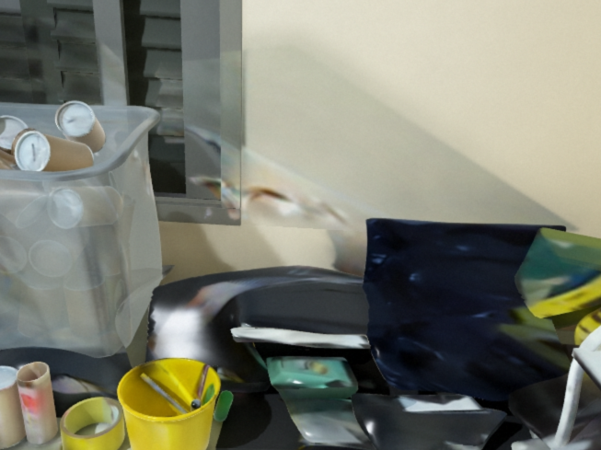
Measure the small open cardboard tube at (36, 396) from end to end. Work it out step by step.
Physical span ≈ 12.6 cm
Endpoints: (31, 363), (43, 443)
Apparent span = √((43 - 31)² + (443 - 363)²) = 81 px
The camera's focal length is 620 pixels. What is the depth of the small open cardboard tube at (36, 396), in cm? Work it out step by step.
Depth = focal length × physical span / apparent span = 620 × 12.6 / 81 = 96.4 cm
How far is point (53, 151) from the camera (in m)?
0.92
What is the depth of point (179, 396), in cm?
102.0
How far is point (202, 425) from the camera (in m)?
0.91
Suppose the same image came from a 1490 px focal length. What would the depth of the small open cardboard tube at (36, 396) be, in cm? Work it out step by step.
Depth = focal length × physical span / apparent span = 1490 × 12.6 / 81 = 231.8 cm
